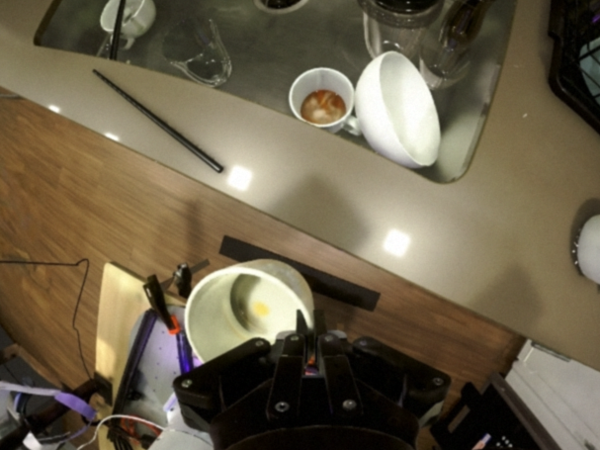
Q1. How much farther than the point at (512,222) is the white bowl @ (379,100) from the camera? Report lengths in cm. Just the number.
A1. 5.4

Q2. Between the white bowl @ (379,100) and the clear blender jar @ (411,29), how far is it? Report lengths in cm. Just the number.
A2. 9.6

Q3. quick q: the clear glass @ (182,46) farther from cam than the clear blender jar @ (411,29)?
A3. Yes

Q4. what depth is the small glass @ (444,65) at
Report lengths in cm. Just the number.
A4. 38.8

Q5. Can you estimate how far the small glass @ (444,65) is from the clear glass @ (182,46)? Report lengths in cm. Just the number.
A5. 41.5

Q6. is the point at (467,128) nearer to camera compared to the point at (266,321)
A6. No

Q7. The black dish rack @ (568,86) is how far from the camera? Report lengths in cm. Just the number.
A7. 20.5

